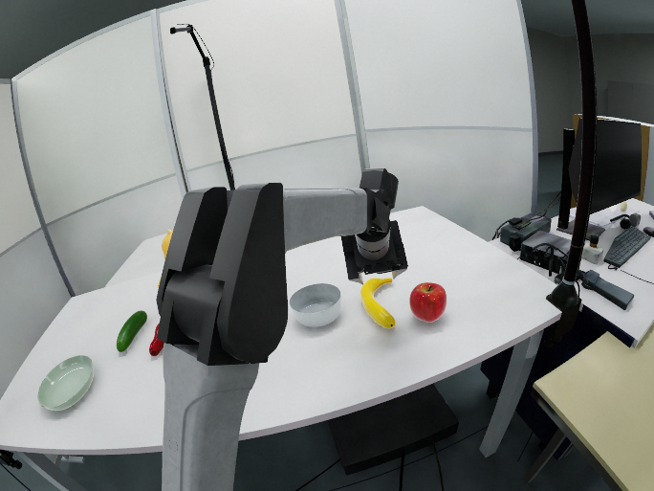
[INFO] farther of point (112, 272) and the light green dish at pixel (54, 394): point (112, 272)
[INFO] distance from camera to the yellow banana at pixel (367, 297): 66.9 centimeters
[INFO] the gray bowl at pixel (312, 301) observed depth: 74.3 centimeters
[INFO] point (136, 116) z-depth: 135.8 centimeters
[INFO] depth of point (303, 197): 27.4 centimeters
[INFO] the red apple at pixel (422, 298) distance from lens: 57.8 centimeters
[INFO] camera range to point (125, 184): 146.7 centimeters
[INFO] depth order point (9, 307) vs point (628, 225) - farther: point (9, 307)
